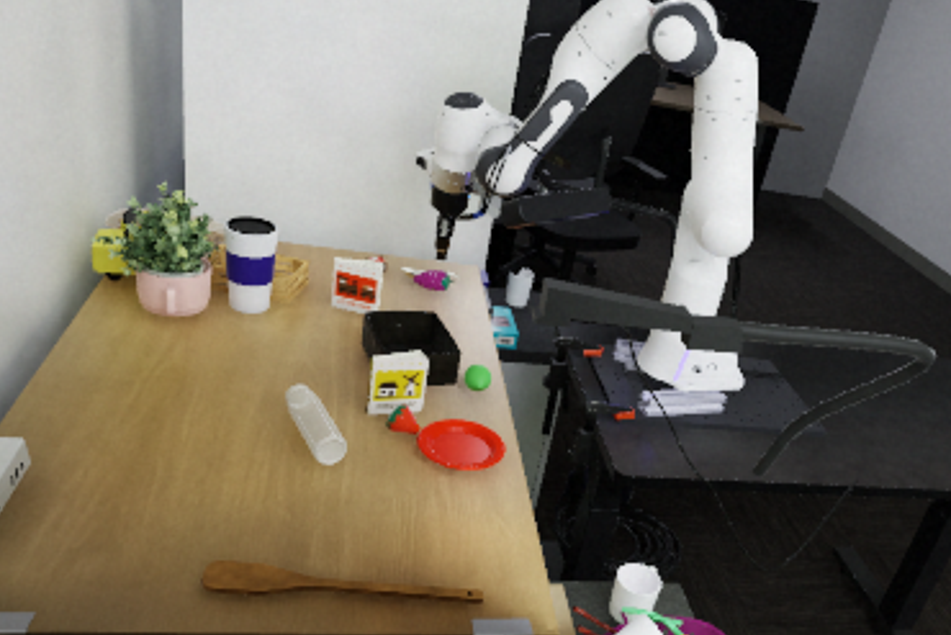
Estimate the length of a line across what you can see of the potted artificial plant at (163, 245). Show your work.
Real size ≈ 17.3 cm
Opposite edges: (123, 271), (209, 216)
Apparent size = √((209 − 123)² + (271 − 216)²) = 102 px
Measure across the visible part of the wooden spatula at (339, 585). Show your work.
Real size ≈ 33.0 cm
Opposite edges: (203, 575), (482, 596)
Apparent size = √((482 − 203)² + (596 − 575)²) = 280 px
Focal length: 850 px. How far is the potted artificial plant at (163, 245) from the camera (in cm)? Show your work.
Distance = focal length × real size / apparent size = 850 × 17.3 / 102 = 144.2 cm
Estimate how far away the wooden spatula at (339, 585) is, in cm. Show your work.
Distance = focal length × real size / apparent size = 850 × 33.0 / 280 = 100.2 cm
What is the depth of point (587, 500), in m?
1.889
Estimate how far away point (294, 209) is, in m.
1.881
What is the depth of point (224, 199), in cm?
184.1
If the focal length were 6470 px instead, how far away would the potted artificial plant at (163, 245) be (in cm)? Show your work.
Distance = focal length × real size / apparent size = 6470 × 17.3 / 102 = 1097.4 cm
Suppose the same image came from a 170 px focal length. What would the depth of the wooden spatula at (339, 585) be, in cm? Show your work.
Distance = focal length × real size / apparent size = 170 × 33.0 / 280 = 20.0 cm
